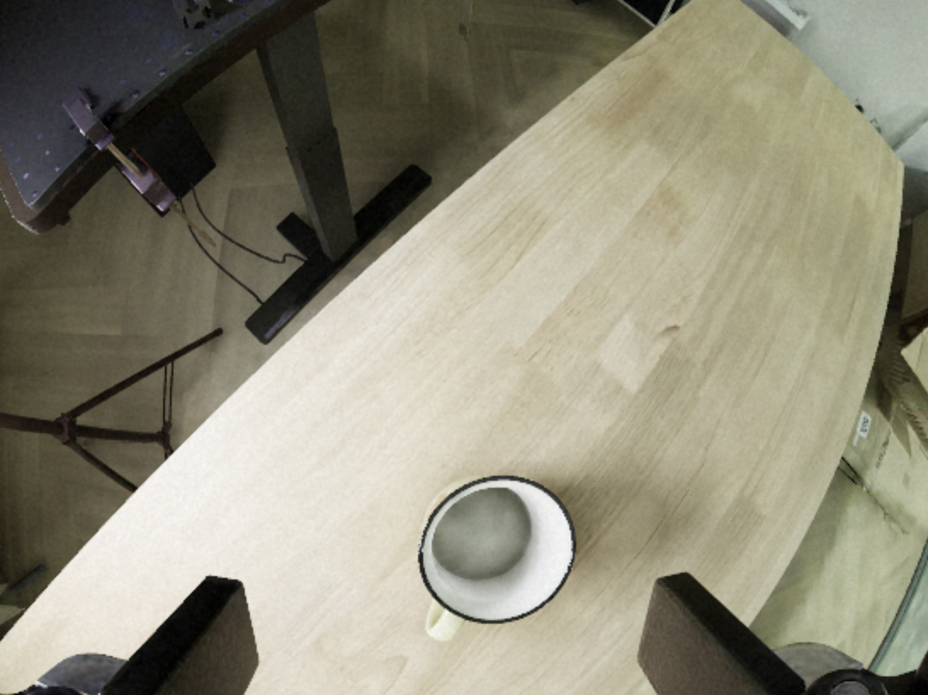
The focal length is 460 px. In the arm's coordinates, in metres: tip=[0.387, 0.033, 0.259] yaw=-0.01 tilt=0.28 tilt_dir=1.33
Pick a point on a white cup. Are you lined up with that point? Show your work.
White cup: at (493, 522)
Where the gripper would land: (415, 485)
Gap right in the picture ~ 0.058 m
Gap up in the picture ~ -0.028 m
Picture right, in the arm's axes = (cos(yaw), sin(yaw)) = (cos(-0.01), sin(-0.01)) = (1.000, -0.010)
Picture up, in the arm's axes = (-sin(yaw), cos(yaw)) = (0.010, 1.000)
Move = gap right * picture right + gap up * picture up = 0.058 * (1.000, -0.010) + (-0.028) * (0.010, 1.000) = (0.058, -0.029) m
Target = tip + move = (0.387, 0.033) + (0.058, -0.029) = (0.445, 0.004) m
Length of the move = sqrt(0.058**2 + (-0.029)**2) = 0.065 m
Lined up (within 0.02 m)? 0.065 >= 0.02, so no
